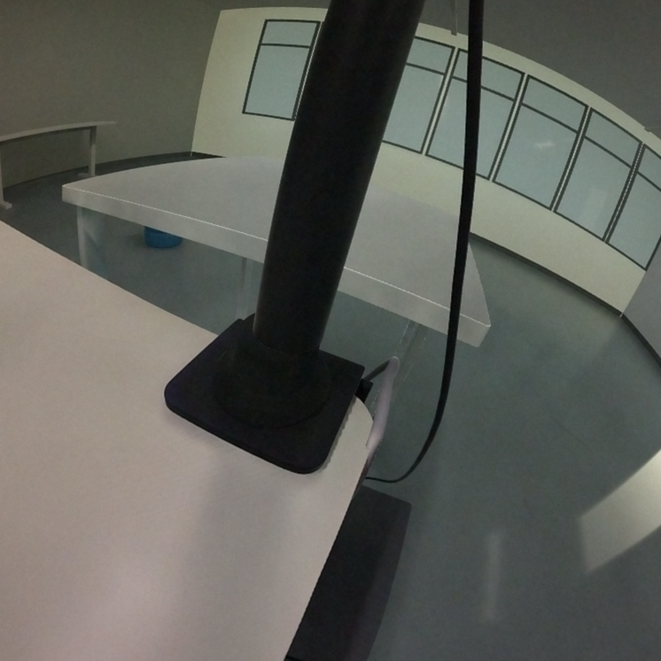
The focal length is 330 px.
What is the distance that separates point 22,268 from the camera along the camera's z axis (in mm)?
173

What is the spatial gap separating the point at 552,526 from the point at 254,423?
52.03 inches

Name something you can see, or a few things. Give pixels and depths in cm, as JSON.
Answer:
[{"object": "side table", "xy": [215, 202], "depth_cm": 37.3}]

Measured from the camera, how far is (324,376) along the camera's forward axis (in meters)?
0.148

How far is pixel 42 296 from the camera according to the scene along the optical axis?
0.512 feet

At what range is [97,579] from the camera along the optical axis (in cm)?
6.2

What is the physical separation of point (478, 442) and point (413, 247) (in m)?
1.061

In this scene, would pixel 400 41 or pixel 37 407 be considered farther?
pixel 37 407

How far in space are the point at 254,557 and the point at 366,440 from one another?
2.80 inches

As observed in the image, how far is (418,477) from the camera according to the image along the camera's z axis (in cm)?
98.5

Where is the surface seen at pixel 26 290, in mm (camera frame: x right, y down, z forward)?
(-209, -28, 156)

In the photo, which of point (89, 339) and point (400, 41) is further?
point (89, 339)

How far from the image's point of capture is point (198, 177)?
478mm

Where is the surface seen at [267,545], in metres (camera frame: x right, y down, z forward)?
(-0.021, 0.071, 0.092)

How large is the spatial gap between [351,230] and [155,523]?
118 mm

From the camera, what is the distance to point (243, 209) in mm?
369

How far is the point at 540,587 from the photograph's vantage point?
664mm

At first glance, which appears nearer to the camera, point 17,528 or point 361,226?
point 17,528
